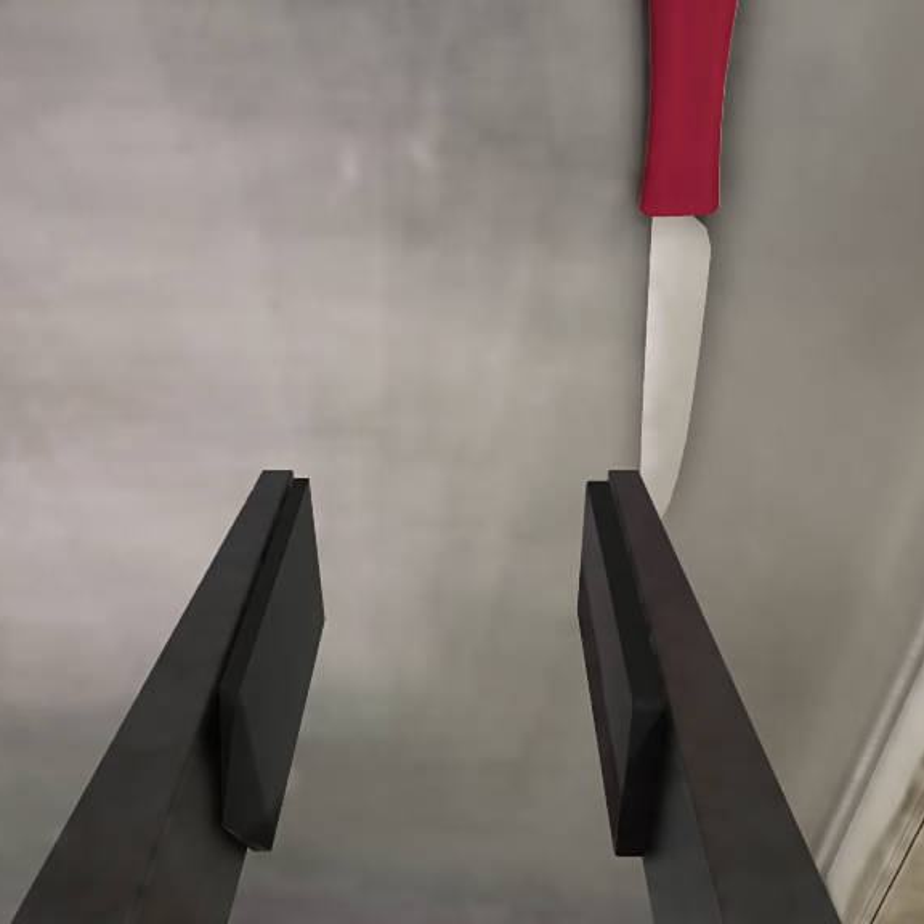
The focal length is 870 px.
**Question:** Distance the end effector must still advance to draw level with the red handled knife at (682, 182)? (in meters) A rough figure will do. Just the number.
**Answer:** 0.10

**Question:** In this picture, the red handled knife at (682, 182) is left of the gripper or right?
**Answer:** right

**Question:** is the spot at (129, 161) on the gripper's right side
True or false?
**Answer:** False.

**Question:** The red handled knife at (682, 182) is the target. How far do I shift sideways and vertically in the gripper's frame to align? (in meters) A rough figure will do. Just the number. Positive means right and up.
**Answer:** 0.05, 0.03

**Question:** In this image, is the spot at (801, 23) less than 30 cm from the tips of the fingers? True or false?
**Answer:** True.

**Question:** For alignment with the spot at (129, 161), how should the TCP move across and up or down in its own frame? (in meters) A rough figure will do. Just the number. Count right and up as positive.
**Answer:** -0.08, 0.03

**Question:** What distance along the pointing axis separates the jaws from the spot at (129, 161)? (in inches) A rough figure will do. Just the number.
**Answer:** 4

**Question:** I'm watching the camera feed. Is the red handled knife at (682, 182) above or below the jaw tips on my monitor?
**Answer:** Above.

